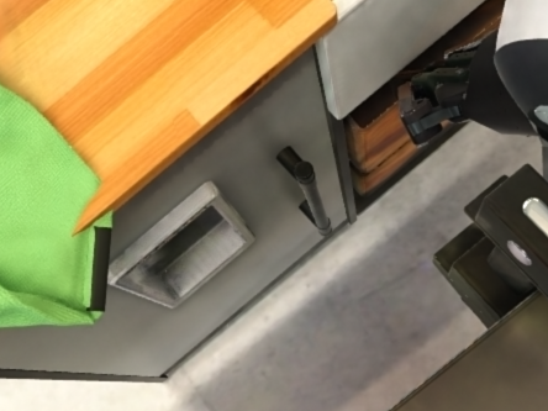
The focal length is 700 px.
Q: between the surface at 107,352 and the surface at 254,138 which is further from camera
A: The surface at 107,352, it's more distant.
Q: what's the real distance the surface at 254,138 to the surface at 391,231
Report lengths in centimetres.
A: Roughly 48.1 cm.
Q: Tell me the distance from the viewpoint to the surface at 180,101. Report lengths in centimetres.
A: Approximately 41.5 cm.
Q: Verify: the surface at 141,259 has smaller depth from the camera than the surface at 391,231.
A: Yes
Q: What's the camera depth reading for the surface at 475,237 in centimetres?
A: That's 29.7 cm.
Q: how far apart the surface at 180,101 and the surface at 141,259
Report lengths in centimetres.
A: Straight line: 14.8 cm.
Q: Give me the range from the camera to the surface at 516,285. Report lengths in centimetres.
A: Around 25.4 cm.
